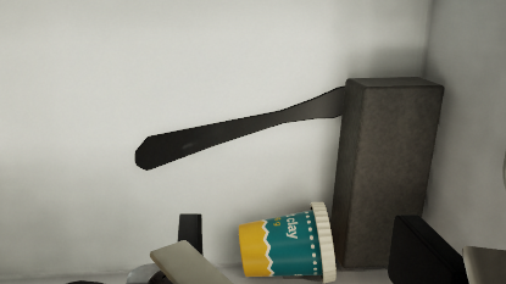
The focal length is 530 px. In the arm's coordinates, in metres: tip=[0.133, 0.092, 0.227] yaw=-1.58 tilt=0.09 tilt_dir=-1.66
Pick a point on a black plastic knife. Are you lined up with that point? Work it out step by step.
Black plastic knife: pixel (167, 149)
Spot straight below the gripper: (217, 111)
Error right in the picture ≈ -0.033 m
Error up in the picture ≈ -0.023 m
Picture right, in the arm's axes = (cos(yaw), sin(yaw)) = (cos(-1.58), sin(-1.58)) = (-0.009, -1.000)
Picture up, in the arm's axes = (-sin(yaw), cos(yaw)) = (1.000, -0.009)
Move = error right * picture right + error up * picture up = -0.033 * (-0.009, -1.000) + (-0.023) * (1.000, -0.009) = (-0.023, 0.033) m
Goal = tip + move = (0.133, 0.092) + (-0.023, 0.033) = (0.110, 0.125) m
Length of the move = sqrt((-0.023)^2 + 0.033^2) = 0.040 m
Lined up (within 0.02 m)? 0.040 >= 0.02, so no
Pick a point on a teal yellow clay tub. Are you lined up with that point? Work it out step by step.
Teal yellow clay tub: pixel (259, 244)
Spot straight below the gripper: (217, 111)
Error right in the picture ≈ 0.023 m
Error up in the picture ≈ -0.079 m
Picture right, in the arm's axes = (cos(yaw), sin(yaw)) = (cos(-1.58), sin(-1.58)) = (-0.009, -1.000)
Picture up, in the arm's axes = (-sin(yaw), cos(yaw)) = (1.000, -0.009)
Move = error right * picture right + error up * picture up = 0.023 * (-0.009, -1.000) + (-0.079) * (1.000, -0.009) = (-0.079, -0.022) m
Goal = tip + move = (0.133, 0.092) + (-0.079, -0.022) = (0.054, 0.070) m
Length of the move = sqrt((-0.079)^2 + (-0.022)^2) = 0.082 m
Lined up (within 0.02 m)? 0.082 >= 0.02, so no
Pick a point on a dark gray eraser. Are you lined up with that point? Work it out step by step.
Dark gray eraser: pixel (400, 131)
Spot straight below the gripper: (217, 111)
Error right in the picture ≈ 0.106 m
Error up in the picture ≈ -0.007 m
Picture right, in the arm's axes = (cos(yaw), sin(yaw)) = (cos(-1.58), sin(-1.58)) = (-0.009, -1.000)
Picture up, in the arm's axes = (-sin(yaw), cos(yaw)) = (1.000, -0.009)
Move = error right * picture right + error up * picture up = 0.106 * (-0.009, -1.000) + (-0.007) * (1.000, -0.009) = (-0.008, -0.106) m
Goal = tip + move = (0.133, 0.092) + (-0.008, -0.106) = (0.125, -0.014) m
Length of the move = sqrt((-0.008)^2 + (-0.106)^2) = 0.106 m
Lined up (within 0.02 m)? 0.106 >= 0.02, so no
